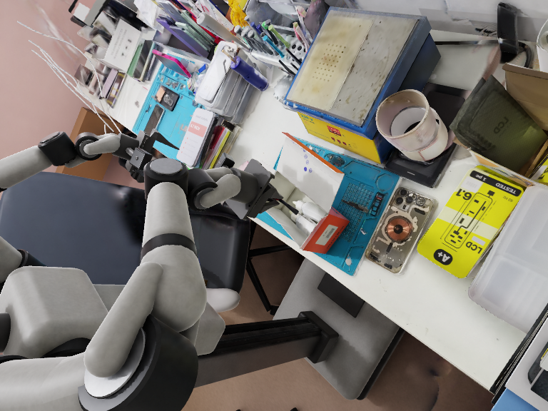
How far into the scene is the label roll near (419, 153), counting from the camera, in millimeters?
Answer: The depth is 621 millimetres.
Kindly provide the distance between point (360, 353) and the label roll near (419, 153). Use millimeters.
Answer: Estimated: 923 millimetres.
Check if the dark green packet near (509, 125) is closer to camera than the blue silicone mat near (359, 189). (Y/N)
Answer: Y.
